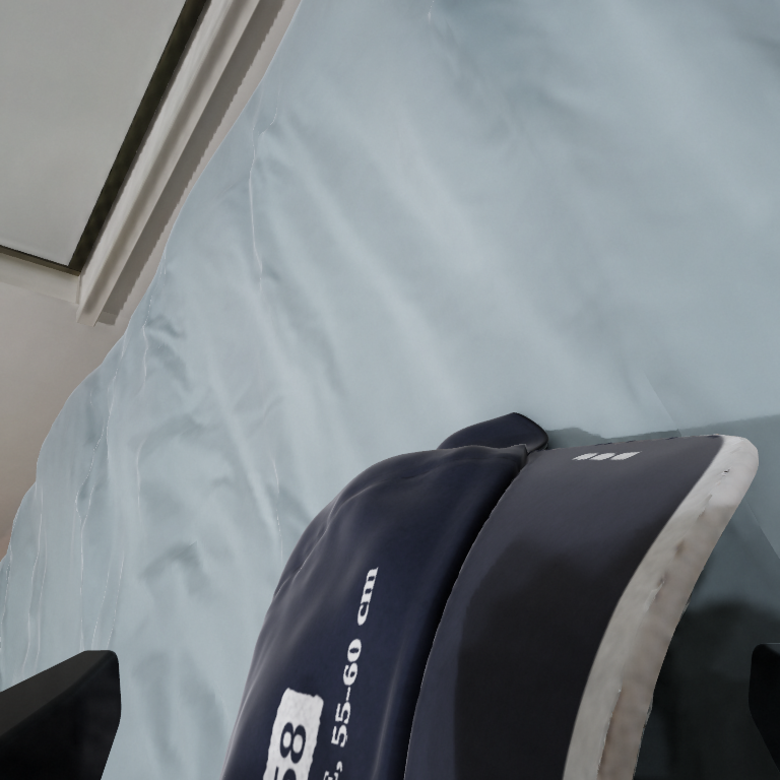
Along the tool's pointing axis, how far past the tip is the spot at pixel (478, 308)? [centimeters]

approximately 19.9cm

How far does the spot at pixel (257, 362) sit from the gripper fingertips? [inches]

approximately 15.4in

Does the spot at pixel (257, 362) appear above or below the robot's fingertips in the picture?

above

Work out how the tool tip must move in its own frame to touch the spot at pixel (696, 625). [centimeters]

7.0cm to the right, then 3.0cm down, then 7.5cm forward

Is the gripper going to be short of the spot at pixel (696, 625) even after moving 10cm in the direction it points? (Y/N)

N

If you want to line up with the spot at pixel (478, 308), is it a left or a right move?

right

